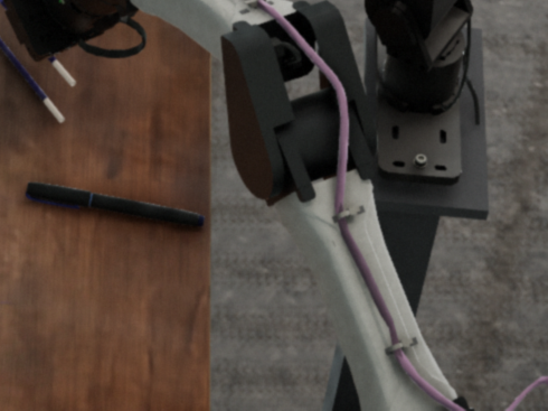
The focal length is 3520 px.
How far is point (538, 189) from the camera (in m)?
3.993
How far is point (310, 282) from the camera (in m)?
3.860
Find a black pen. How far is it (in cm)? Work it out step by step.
Location: (117, 207)
Edges: (91, 200), (203, 221)
Apparent size = √((203 - 91)² + (221 - 200)²) = 114 px
Real size ≈ 9.4 cm
Depth = focal length · real size / apparent size = 3520 · 9.4 / 114 = 290.2 cm
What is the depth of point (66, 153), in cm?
296.2
